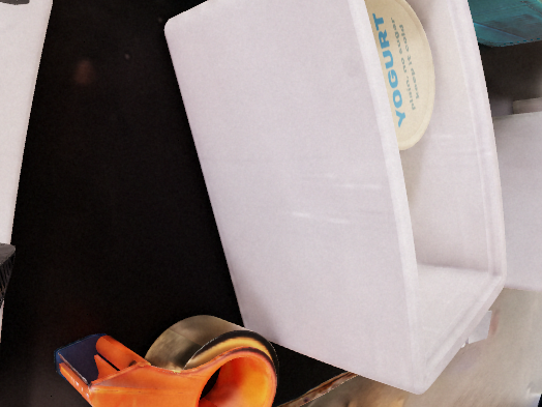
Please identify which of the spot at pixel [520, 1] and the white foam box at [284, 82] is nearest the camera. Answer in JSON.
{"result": "white foam box at [284, 82]"}
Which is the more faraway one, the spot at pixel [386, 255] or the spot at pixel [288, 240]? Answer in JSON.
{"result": "spot at pixel [288, 240]"}
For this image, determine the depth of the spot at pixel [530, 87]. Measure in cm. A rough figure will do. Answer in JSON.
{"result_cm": 98}
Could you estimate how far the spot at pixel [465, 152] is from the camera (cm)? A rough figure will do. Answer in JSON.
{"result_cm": 37}
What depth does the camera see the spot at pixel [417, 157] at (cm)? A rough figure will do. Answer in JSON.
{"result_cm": 40}
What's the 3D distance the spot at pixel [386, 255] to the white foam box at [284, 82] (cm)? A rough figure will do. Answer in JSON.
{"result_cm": 12}
